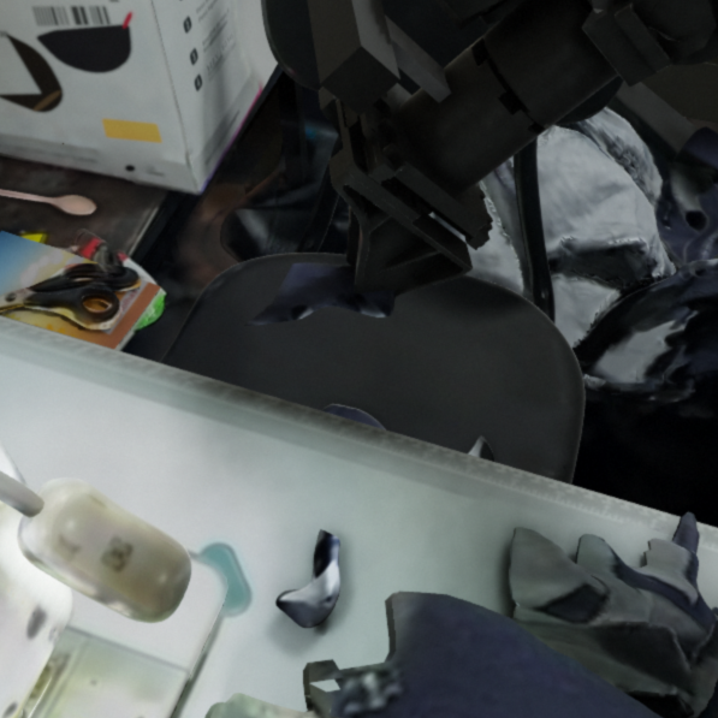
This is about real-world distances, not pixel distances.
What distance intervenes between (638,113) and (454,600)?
111.2 centimetres

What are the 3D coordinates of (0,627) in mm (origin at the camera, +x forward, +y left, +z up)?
(331, 128, -96)

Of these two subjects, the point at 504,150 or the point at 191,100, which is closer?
the point at 504,150

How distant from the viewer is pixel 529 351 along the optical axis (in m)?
0.931

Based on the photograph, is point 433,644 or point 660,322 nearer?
point 433,644

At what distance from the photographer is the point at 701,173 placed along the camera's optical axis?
120.7cm

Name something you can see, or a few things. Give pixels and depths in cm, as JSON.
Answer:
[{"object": "dark blue scrap", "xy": [302, 300], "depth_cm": 55.6}, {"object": "black handled scissors", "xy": [55, 298], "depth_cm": 88.2}]

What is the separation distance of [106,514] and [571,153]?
842 mm

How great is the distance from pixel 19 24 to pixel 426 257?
1.826ft

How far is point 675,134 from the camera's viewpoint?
1294mm

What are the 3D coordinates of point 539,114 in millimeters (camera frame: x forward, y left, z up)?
(448, -87, 118)

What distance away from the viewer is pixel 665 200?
3.965 ft

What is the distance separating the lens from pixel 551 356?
0.926 m

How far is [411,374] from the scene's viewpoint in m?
0.924

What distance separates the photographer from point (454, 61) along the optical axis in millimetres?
462

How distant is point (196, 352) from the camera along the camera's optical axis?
0.949 metres

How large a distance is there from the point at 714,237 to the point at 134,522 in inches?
36.53

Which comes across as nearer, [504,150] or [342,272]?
[504,150]
